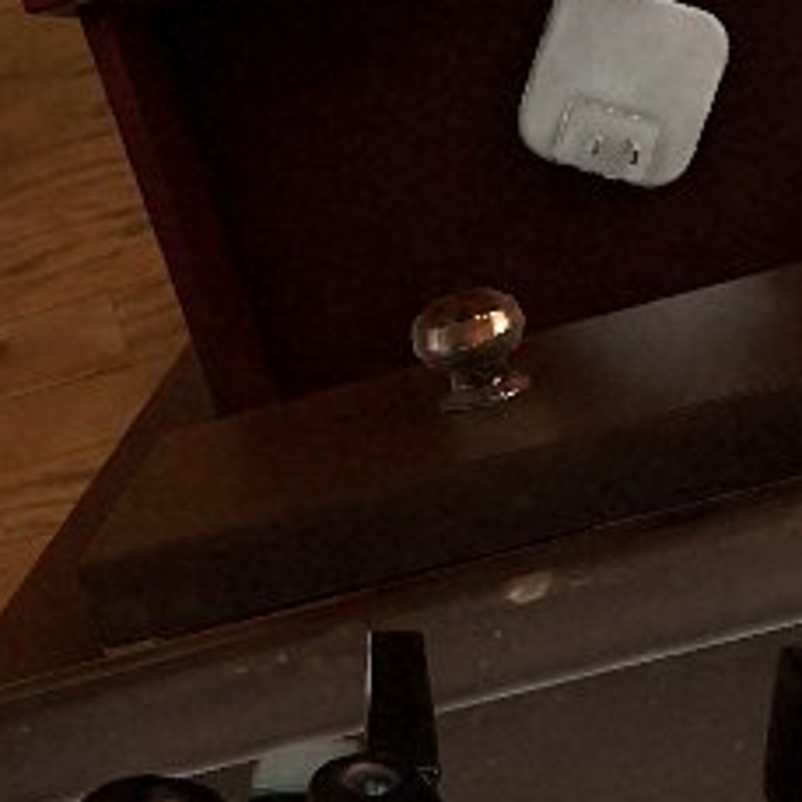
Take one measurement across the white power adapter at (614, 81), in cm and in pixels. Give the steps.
Real size ≈ 6.0 cm
Endpoints: (536, 58), (710, 110)
Size in pixels = √((710 − 536)² + (110 − 58)²) = 182 px
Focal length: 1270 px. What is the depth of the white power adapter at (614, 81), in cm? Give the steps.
Distance from the camera = focal length × real size / size in pixels = 1270 × 6.0 / 182 = 41.9 cm
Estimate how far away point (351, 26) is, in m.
0.434
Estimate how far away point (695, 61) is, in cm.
41.5
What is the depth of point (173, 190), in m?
0.386
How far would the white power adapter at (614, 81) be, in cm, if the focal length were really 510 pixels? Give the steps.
Distance from the camera = focal length × real size / size in pixels = 510 × 6.0 / 182 = 16.8 cm
